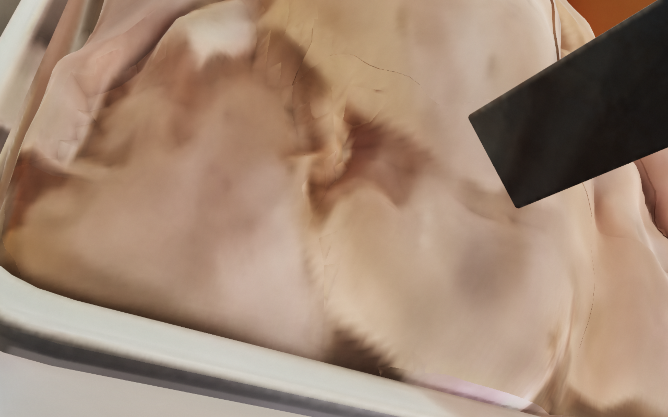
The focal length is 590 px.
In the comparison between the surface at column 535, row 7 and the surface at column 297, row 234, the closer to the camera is the surface at column 297, row 234.
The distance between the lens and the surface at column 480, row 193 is 19.6 centimeters.
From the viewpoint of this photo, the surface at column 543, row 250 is 19.7 centimeters away.
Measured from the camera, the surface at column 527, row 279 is 19.4 centimeters away.
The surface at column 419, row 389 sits 18.9 centimeters from the camera.
